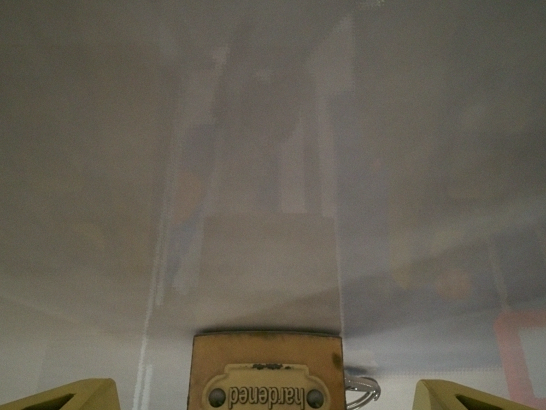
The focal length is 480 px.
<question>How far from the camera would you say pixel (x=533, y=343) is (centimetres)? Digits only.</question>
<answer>10.2</answer>
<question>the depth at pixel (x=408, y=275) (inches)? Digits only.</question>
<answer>2.7</answer>
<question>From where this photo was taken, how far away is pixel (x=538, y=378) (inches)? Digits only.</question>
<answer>5.3</answer>
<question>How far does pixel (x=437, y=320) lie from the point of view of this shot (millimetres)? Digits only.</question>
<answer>88</answer>
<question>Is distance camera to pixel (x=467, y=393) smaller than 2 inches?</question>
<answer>no</answer>
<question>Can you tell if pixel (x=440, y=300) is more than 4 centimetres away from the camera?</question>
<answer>yes</answer>
